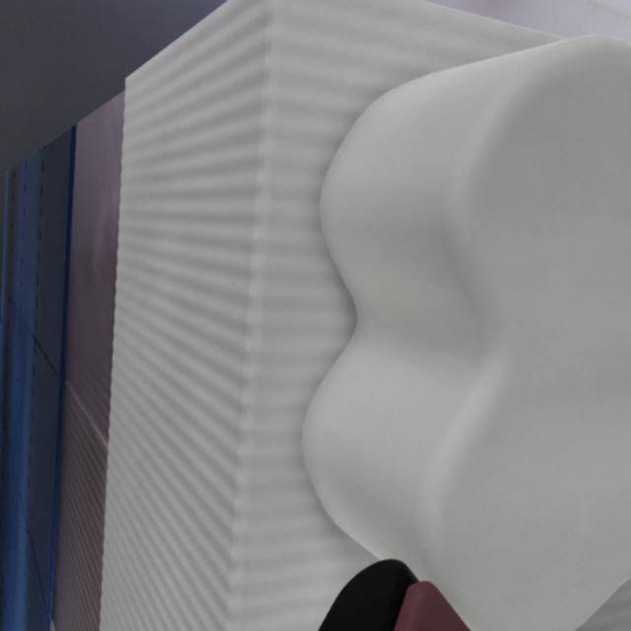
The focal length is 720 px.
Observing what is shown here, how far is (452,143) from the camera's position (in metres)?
0.12

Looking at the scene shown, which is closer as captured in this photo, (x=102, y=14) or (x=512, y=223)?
(x=512, y=223)

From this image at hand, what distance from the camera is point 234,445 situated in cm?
16.6

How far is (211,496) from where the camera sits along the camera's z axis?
180 millimetres

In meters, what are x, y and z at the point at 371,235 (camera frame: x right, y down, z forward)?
(0.011, -0.016, 0.145)

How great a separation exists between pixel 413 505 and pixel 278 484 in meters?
0.05

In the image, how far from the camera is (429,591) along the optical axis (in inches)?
4.30

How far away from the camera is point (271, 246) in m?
0.16

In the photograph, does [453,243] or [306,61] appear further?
[306,61]

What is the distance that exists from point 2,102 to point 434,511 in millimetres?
975

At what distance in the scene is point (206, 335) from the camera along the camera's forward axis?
0.19 meters

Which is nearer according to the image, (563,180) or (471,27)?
(563,180)

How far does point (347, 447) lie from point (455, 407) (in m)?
0.03

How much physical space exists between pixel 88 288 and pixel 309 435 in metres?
0.23

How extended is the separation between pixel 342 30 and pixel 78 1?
3.092ft

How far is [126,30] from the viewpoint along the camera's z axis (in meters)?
1.00

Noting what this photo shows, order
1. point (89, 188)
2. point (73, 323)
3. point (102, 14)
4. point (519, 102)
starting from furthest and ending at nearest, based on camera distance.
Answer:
point (102, 14), point (73, 323), point (89, 188), point (519, 102)

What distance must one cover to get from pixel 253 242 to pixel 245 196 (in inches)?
0.47

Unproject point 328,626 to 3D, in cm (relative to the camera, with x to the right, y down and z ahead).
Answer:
(0.2, 4.9, 11.4)

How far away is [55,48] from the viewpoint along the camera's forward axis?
0.96m

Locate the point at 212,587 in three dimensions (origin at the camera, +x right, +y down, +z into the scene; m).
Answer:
(-0.025, 0.067, 0.178)

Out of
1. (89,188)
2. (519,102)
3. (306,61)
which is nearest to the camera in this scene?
(519,102)

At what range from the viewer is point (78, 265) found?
0.40m
